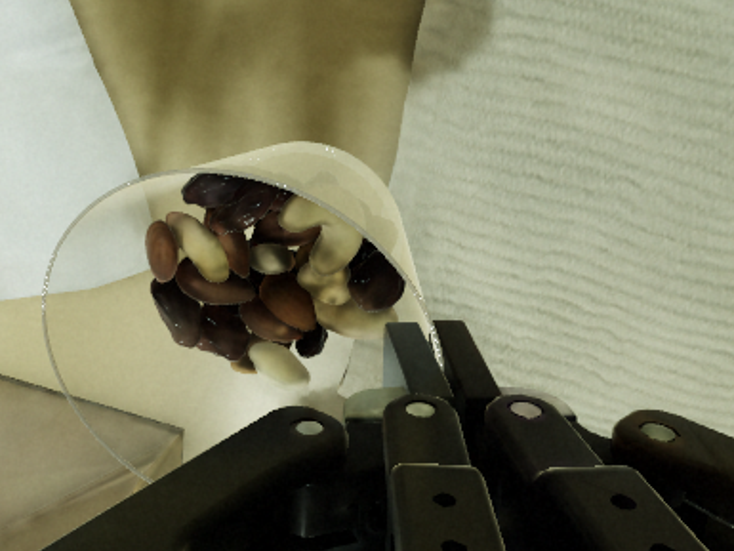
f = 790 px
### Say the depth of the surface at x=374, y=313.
roughly 8.1 in

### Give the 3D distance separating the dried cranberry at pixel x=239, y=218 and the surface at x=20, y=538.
roughly 8.1 in

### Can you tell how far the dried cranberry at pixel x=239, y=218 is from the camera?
roughly 6.9 in

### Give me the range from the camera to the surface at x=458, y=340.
roughly 6.3 in

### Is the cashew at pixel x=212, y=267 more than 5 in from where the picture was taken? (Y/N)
Y

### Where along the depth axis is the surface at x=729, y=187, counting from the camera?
roughly 10.3 in

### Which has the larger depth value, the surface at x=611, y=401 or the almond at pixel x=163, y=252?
the surface at x=611, y=401

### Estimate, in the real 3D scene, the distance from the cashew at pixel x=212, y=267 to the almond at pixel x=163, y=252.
roughly 0.5 in

